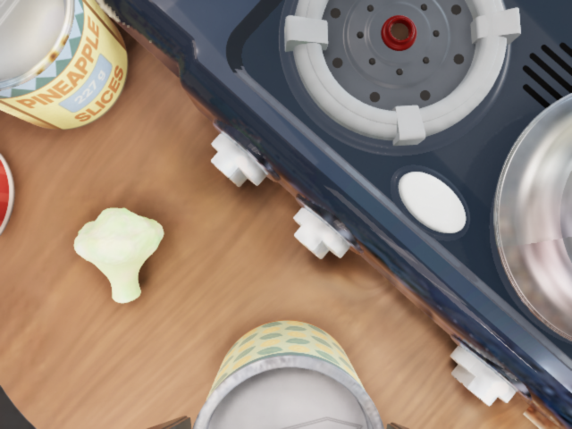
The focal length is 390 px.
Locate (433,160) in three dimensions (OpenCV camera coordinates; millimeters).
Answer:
(57, -21, 149)

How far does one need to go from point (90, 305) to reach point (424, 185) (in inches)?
6.27

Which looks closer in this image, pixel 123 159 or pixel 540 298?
pixel 540 298

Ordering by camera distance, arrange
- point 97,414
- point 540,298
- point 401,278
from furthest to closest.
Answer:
point 97,414, point 401,278, point 540,298

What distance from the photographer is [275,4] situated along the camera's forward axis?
0.150 m

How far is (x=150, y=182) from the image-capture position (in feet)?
0.613

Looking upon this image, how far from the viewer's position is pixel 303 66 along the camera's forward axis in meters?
0.143

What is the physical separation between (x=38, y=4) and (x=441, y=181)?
162mm

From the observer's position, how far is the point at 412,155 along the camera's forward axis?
0.149 metres

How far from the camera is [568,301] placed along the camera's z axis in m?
0.128

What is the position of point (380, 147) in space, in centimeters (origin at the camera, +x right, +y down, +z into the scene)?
(3.6, -2.5, 14.7)

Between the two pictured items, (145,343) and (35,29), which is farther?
(145,343)

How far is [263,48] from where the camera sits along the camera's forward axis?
150mm

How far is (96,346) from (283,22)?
6.54 inches

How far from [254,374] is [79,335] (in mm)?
102

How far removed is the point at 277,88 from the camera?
0.149 metres

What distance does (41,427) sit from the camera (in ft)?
0.598
